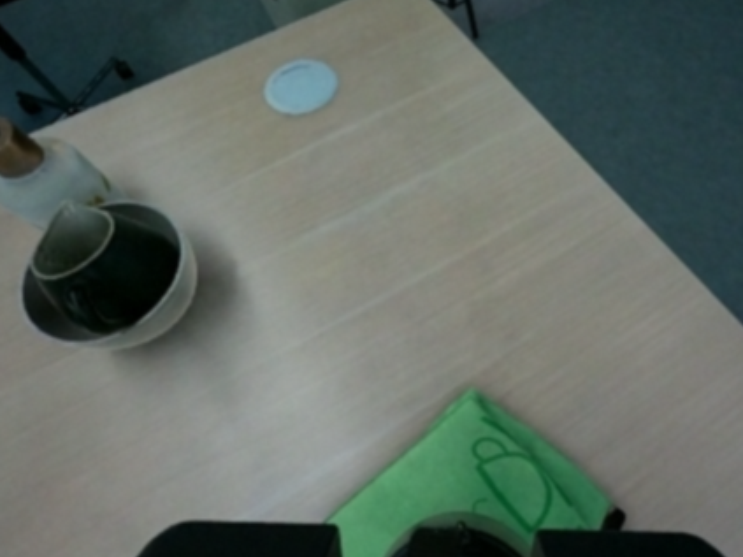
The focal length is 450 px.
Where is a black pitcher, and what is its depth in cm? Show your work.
Location: (129, 259)
Edges: (70, 321), (130, 219)
Size in pixels = sqrt((130 - 70)^2 + (321 - 219)^2) = 118 px
Real size: about 8.1 cm
Distance from the camera = focal length * real size / size in pixels = 450 * 8.1 / 118 = 30.9 cm
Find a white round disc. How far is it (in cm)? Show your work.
Location: (299, 76)
Edges: (266, 98), (335, 75)
Size in pixels = sqrt((335 - 266)^2 + (98 - 75)^2) = 73 px
Real size: about 7.5 cm
Distance from the camera = focal length * real size / size in pixels = 450 * 7.5 / 73 = 46.2 cm
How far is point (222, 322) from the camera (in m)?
0.37
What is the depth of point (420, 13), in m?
0.51
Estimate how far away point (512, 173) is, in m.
0.41
